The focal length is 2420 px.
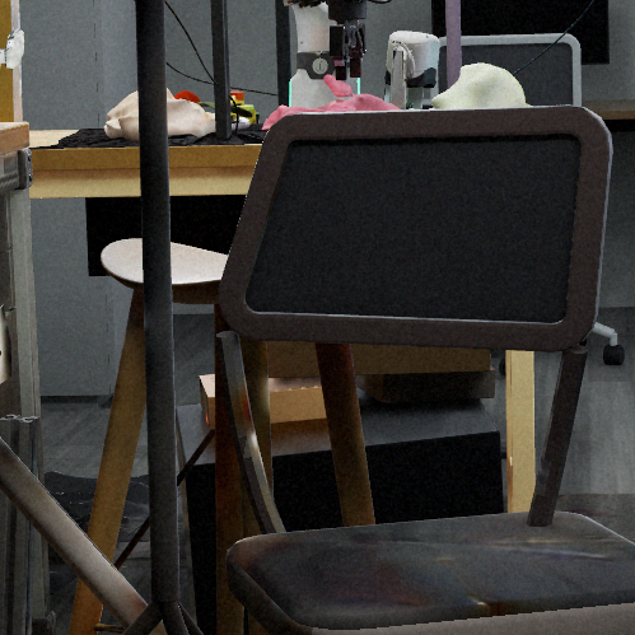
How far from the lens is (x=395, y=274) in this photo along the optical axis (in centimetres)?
296.9

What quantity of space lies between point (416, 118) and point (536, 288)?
9.87 inches

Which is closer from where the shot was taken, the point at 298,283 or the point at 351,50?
the point at 298,283

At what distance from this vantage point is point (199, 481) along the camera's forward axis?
11.721 feet

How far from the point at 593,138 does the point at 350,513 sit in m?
0.650

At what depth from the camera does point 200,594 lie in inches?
142.27

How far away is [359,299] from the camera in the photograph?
298.5cm

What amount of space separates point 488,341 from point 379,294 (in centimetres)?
14.8

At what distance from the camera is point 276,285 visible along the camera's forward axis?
3015mm

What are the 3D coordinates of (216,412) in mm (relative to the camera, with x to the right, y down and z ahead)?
(-141, 134, 3395)

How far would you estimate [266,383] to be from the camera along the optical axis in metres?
3.151

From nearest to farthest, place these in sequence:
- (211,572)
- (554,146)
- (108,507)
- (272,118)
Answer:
1. (554,146)
2. (108,507)
3. (211,572)
4. (272,118)

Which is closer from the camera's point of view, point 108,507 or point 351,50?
point 108,507

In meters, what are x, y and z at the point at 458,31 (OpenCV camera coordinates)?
(0.320, -0.648, 5.481)

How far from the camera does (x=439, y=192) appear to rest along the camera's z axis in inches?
115.81

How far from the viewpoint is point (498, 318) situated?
2.936 m

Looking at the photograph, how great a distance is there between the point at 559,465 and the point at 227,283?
1.541ft
